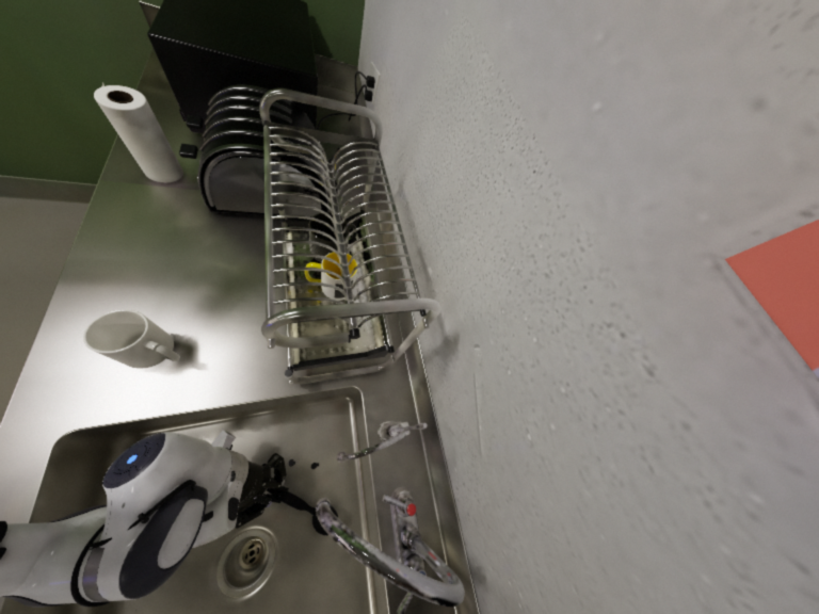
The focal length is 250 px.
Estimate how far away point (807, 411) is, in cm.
13.5
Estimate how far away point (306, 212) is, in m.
0.774
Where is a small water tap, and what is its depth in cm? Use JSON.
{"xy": [385, 430], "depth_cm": 54.8}
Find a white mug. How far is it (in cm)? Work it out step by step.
Position in the image: (121, 337)
Opposite edges: (123, 364), (144, 315)
Size in the image = sqrt((144 - 123)^2 + (364 - 315)^2) = 53 px
Physical size ≈ 10.0 cm
Distance from the camera = focal length * physical size / size in the image = 250 * 10.0 / 53 = 47.2 cm
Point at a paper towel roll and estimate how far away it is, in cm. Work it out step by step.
Position in the image: (139, 134)
Opposite edges: (123, 142), (156, 120)
Size in the image = sqrt((156 - 123)^2 + (142 - 120)^2) = 40 px
Physical size ≈ 9.5 cm
Distance from the camera = focal length * physical size / size in the image = 250 * 9.5 / 40 = 59.4 cm
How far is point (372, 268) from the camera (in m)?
0.665
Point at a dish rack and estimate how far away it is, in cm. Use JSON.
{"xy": [326, 338], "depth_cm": 38.3}
